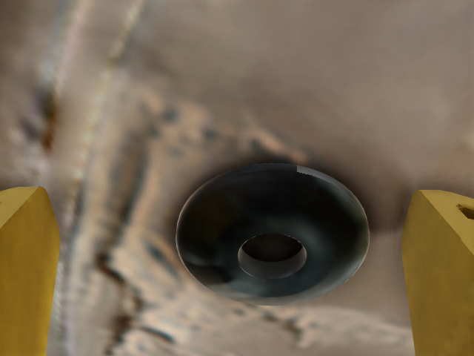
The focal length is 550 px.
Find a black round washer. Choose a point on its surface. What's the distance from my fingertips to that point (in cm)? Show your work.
Where the fingertips would meet: pixel (229, 218), depth ≈ 10.0 cm
Black round washer: pixel (288, 187), depth ≈ 9.1 cm
Ahead = object depth - fingertip depth = 9.1 - 10.0 = -0.9 cm
Right of the fingertips ≈ 1.0 cm
Down from the fingertips ≈ -0.6 cm
Straight-line distance = √(ahead² + right² + down²) = √((-0.9)² + 1.0² + (-0.6)²) = 1.5 cm
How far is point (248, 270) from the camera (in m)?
0.10
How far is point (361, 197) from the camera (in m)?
0.10
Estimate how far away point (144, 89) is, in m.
0.09
